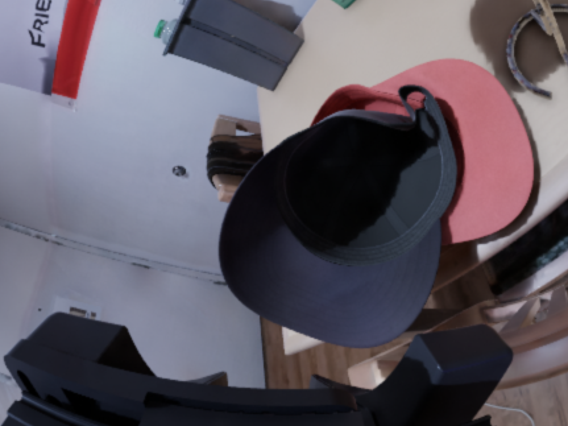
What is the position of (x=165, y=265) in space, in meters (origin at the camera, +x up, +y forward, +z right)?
(-0.376, 1.891, -0.835)

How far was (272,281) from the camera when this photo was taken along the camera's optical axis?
0.772 ft

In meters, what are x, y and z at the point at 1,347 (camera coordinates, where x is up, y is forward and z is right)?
(-0.775, 0.924, -1.570)

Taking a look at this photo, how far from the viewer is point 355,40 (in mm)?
513

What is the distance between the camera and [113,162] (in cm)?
118.5

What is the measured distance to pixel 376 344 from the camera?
0.206 meters

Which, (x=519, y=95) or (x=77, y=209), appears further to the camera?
(x=77, y=209)

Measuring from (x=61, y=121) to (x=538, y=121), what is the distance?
4.815 feet

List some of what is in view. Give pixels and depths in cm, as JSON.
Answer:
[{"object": "dark grey cap", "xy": [343, 213], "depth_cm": 30.6}, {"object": "metal stand", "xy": [525, 20], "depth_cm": 19.7}, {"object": "grey bin", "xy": [214, 44], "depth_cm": 68.3}, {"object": "wooden chair", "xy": [228, 124], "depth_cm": 97.5}]

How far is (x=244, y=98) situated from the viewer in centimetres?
104.6

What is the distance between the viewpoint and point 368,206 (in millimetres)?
313

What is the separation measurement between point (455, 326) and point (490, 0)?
1.432 ft

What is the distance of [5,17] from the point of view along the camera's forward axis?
0.505 m

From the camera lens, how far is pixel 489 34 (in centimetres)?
25.0

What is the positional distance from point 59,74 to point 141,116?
40.1cm

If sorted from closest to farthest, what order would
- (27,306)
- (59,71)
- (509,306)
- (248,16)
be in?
(509,306)
(248,16)
(59,71)
(27,306)

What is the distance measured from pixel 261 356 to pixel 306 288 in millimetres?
1897

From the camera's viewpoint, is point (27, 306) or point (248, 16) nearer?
point (248, 16)
